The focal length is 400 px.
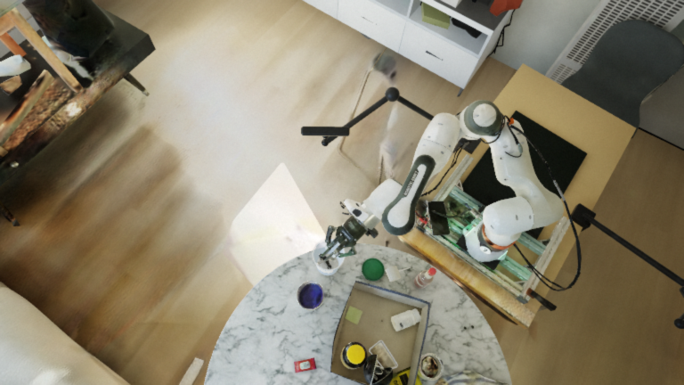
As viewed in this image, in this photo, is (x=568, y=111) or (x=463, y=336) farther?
(x=568, y=111)

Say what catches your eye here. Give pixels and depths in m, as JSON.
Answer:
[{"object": "blue round container", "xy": [307, 300], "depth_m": 1.360}, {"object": "clear plastic tray", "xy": [384, 359], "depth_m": 1.390}, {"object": "white pill bottle", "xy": [411, 315], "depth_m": 1.410}, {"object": "yellow lid jar", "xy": [356, 365], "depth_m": 1.258}]

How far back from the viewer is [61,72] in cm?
200.6

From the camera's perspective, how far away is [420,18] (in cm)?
259.4

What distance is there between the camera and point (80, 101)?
2.18m

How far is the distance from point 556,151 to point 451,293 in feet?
2.79

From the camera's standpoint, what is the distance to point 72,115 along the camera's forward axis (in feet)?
7.16

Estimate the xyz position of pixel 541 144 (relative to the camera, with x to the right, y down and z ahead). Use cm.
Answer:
(90.9, -21.7, 182.4)

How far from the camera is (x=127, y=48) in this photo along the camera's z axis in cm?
229.0

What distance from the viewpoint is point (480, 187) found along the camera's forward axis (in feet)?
5.63

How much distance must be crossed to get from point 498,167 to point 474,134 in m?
0.13

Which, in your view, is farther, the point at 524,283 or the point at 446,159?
the point at 524,283

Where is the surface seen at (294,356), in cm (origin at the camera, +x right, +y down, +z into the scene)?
(-16.4, 56.2, 138.1)

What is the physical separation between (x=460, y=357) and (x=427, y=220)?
515mm

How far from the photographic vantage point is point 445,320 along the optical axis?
57.63 inches

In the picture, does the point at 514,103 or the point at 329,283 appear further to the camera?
the point at 514,103

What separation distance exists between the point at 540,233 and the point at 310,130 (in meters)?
1.03

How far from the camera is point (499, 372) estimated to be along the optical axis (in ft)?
4.59
